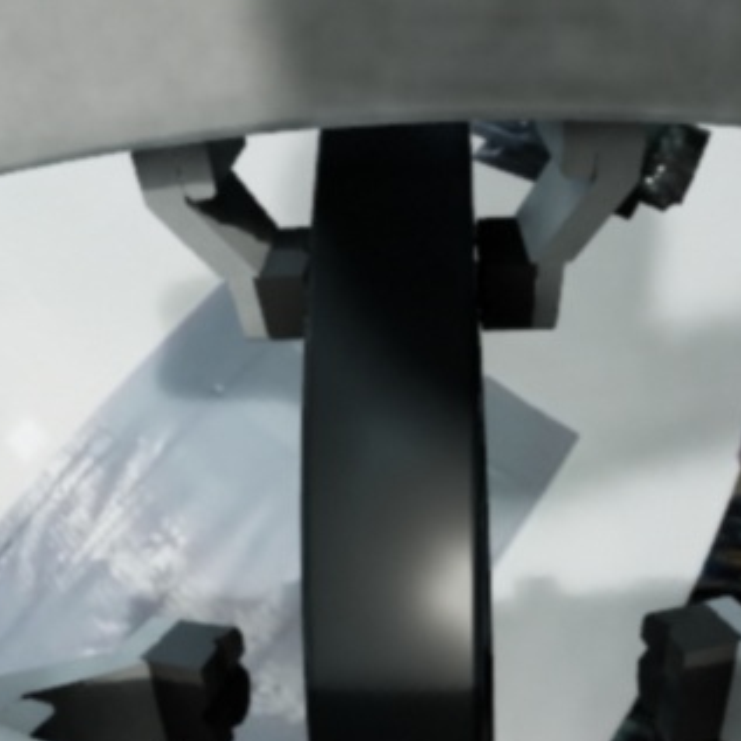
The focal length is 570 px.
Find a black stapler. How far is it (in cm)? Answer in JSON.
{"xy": [421, 543], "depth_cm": 7.5}
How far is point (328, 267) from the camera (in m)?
0.10
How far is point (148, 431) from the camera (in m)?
0.23
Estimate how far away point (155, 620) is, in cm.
7.5
